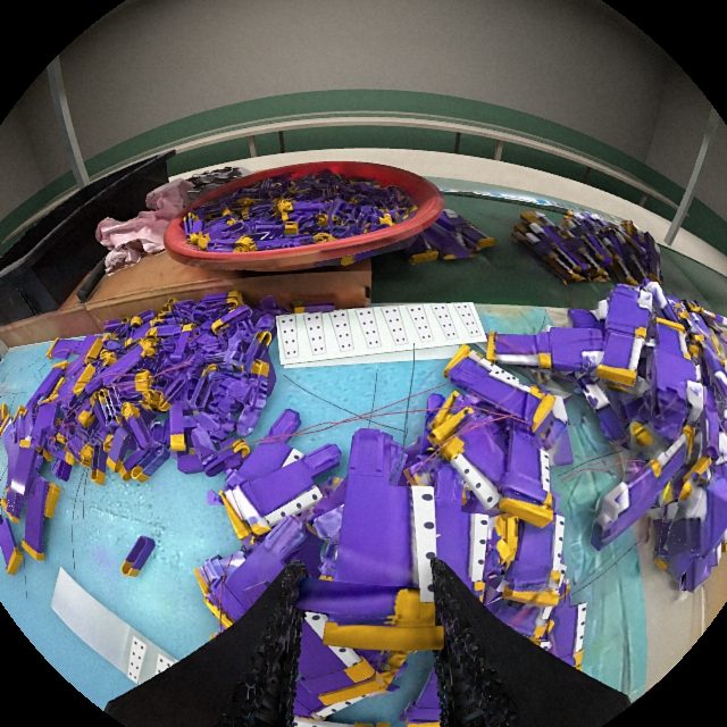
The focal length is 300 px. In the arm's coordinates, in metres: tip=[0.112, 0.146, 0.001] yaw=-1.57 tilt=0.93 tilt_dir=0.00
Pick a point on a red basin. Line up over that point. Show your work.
Red basin: at (429, 212)
Going straight down, the gripper lands at: (365, 569)
Offset right in the picture ≈ 0.058 m
Offset up in the picture ≈ 0.262 m
Picture right, in the arm's axes = (cos(yaw), sin(yaw)) = (cos(-1.57), sin(-1.57)) = (0.001, -1.000)
Picture up, in the arm's axes = (-sin(yaw), cos(yaw)) = (1.000, 0.001)
Move = offset right × picture right + offset up × picture up = 0.058 × (0.001, -1.000) + 0.262 × (1.000, 0.001) = (0.262, -0.058) m
Target = tip + move = (0.112, 0.146) + (0.262, -0.058) = (0.374, 0.088) m
Distance to move = √(0.262² + (-0.058)²) = 0.268 m
Lined up before moving (within 0.02 m)? 0.268 ≥ 0.02, so no
